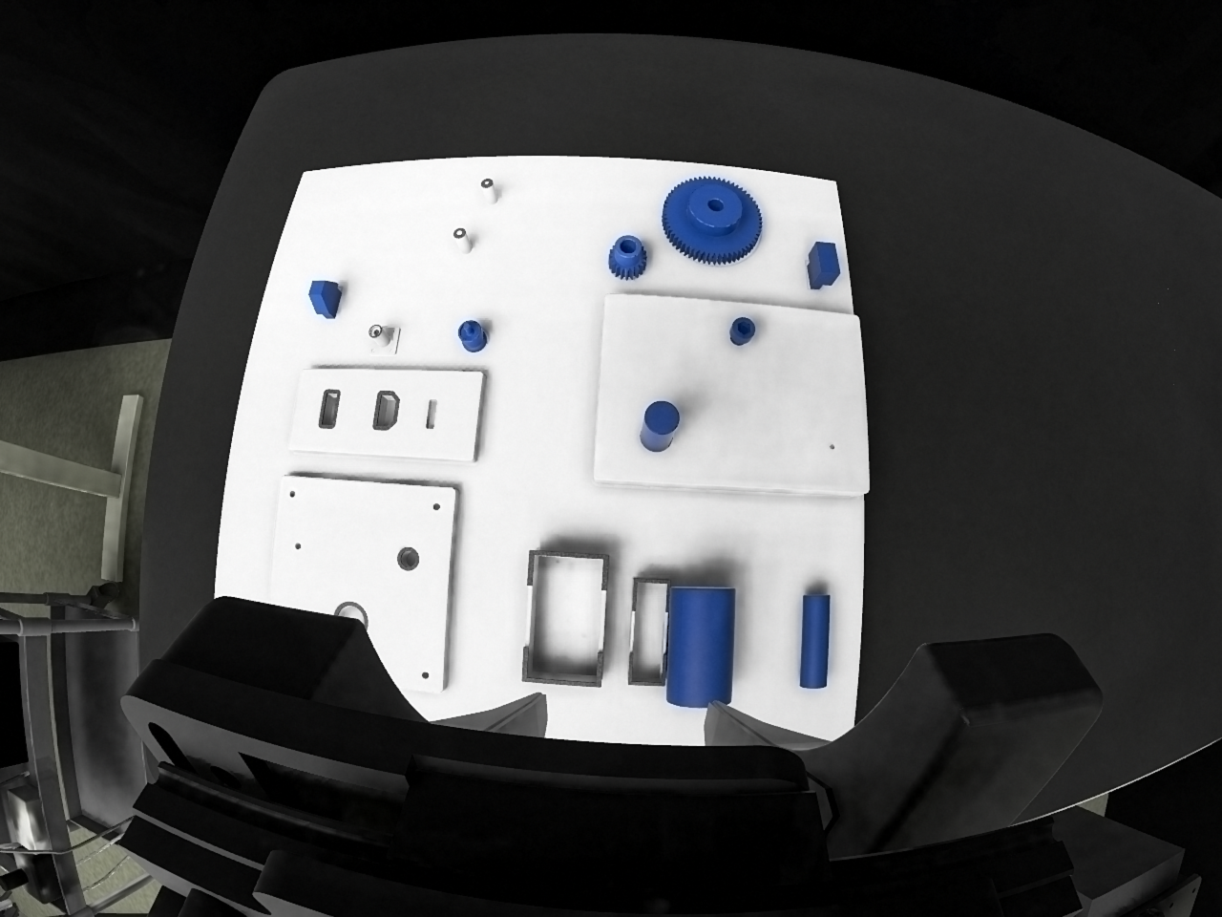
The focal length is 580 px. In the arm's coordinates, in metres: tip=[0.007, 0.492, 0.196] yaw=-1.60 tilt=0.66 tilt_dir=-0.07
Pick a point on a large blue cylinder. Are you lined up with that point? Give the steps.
Large blue cylinder: at (691, 665)
Spot straight below the gripper: (618, 646)
Gap right in the picture ≈ 0.034 m
Gap up in the picture ≈ -0.004 m
Picture right, in the arm's axes = (cos(yaw), sin(yaw)) = (cos(-1.60), sin(-1.60)) = (-0.029, -1.000)
Picture up, in the arm's axes = (-sin(yaw), cos(yaw)) = (1.000, -0.029)
Move = gap right × picture right + gap up × picture up = 0.034 × (-0.029, -1.000) + (-0.004) × (1.000, -0.029) = (-0.005, -0.034) m
Target = tip + move = (0.007, 0.492) + (-0.005, -0.034) = (0.002, 0.458) m
Distance to move = √((-0.005)² + (-0.034)²) = 0.034 m
Lined up (within 0.02 m)? 0.034 ≥ 0.02, so no
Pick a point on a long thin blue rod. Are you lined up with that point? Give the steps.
Long thin blue rod: at (811, 639)
Spot straight below the gripper: (618, 646)
Gap right in the picture ≈ 0.100 m
Gap up in the picture ≈ 0.007 m
Picture right, in the arm's axes = (cos(yaw), sin(yaw)) = (cos(-1.60), sin(-1.60)) = (-0.029, -1.000)
Picture up, in the arm's axes = (-sin(yaw), cos(yaw)) = (1.000, -0.029)
Move = gap right × picture right + gap up × picture up = 0.100 × (-0.029, -1.000) + 0.007 × (1.000, -0.029) = (0.004, -0.100) m
Target = tip + move = (0.007, 0.492) + (0.004, -0.100) = (0.011, 0.392) m
Distance to move = √(0.004² + (-0.100)²) = 0.100 m
Lined up (within 0.02 m)? 0.100 ≥ 0.02, so no
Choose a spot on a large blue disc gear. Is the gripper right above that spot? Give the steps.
Large blue disc gear: at (721, 224)
Spot straight below the gripper: (618, 646)
Gap right in the picture ≈ 0.048 m
Gap up in the picture ≈ 0.239 m
Picture right, in the arm's axes = (cos(yaw), sin(yaw)) = (cos(-1.60), sin(-1.60)) = (-0.029, -1.000)
Picture up, in the arm's axes = (-sin(yaw), cos(yaw)) = (1.000, -0.029)
Move = gap right × picture right + gap up × picture up = 0.048 × (-0.029, -1.000) + 0.239 × (1.000, -0.029) = (0.238, -0.055) m
Target = tip + move = (0.007, 0.492) + (0.238, -0.055) = (0.245, 0.437) m
Distance to move = √(0.238² + (-0.055)²) = 0.244 m
Lined up (within 0.02 m)? 0.244 ≥ 0.02, so no
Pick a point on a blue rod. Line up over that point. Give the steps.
Blue rod: at (665, 422)
Spot straight below the gripper: (618, 646)
Gap right in the picture ≈ 0.015 m
Gap up in the picture ≈ 0.107 m
Picture right, in the arm's axes = (cos(yaw), sin(yaw)) = (cos(-1.60), sin(-1.60)) = (-0.029, -1.000)
Picture up, in the arm's axes = (-sin(yaw), cos(yaw)) = (1.000, -0.029)
Move = gap right × picture right + gap up × picture up = 0.015 × (-0.029, -1.000) + 0.107 × (1.000, -0.029) = (0.107, -0.018) m
Target = tip + move = (0.007, 0.492) + (0.107, -0.018) = (0.114, 0.474) m
Distance to move = √(0.107² + (-0.018)²) = 0.109 m
Lined up before the move (within 0.02 m)? 0.109 ≥ 0.02, so no
